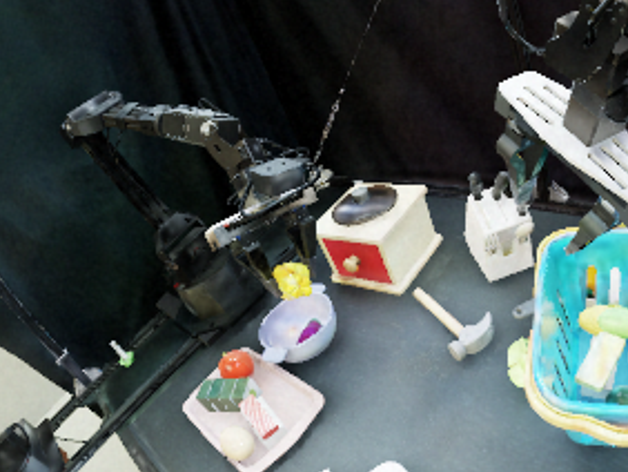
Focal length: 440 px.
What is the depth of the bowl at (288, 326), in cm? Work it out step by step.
Physical size ≈ 12.3 cm
Edge pixels: (260, 344), (334, 312)
Apparent size = √((334 - 260)² + (344 - 312)²) = 81 px
Depth = focal length · physical size / apparent size = 440 · 12.3 / 81 = 66.8 cm
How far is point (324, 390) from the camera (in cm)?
59.7
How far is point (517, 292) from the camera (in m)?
0.600
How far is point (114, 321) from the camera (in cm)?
83.0
